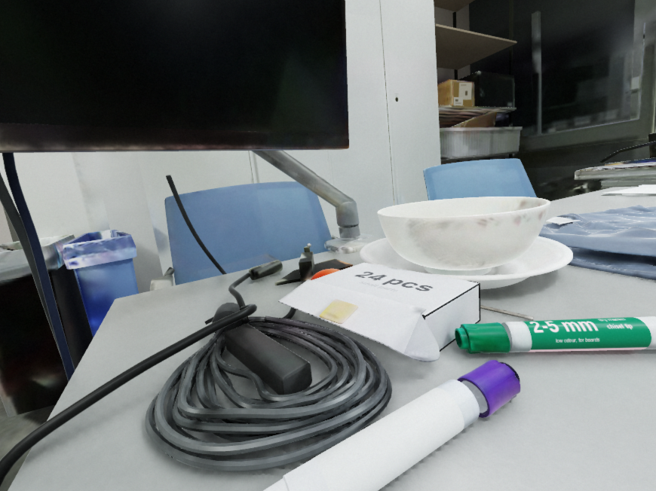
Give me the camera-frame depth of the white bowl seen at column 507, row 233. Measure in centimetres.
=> 26.3 centimetres
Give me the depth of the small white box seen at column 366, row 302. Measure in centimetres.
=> 20.6 centimetres
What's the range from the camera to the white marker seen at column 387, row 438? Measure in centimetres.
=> 11.8 centimetres
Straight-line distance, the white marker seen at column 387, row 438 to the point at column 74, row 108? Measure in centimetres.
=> 28.9 centimetres
